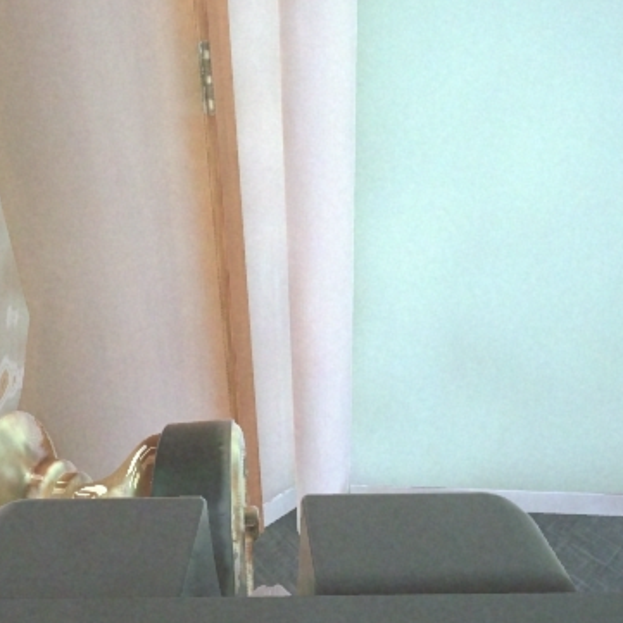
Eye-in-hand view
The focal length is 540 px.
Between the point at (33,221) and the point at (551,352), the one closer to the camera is the point at (33,221).
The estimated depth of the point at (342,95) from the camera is 86 cm.
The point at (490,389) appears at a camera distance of 124 cm.
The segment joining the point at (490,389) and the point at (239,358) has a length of 57 cm.
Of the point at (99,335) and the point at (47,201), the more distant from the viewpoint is the point at (99,335).
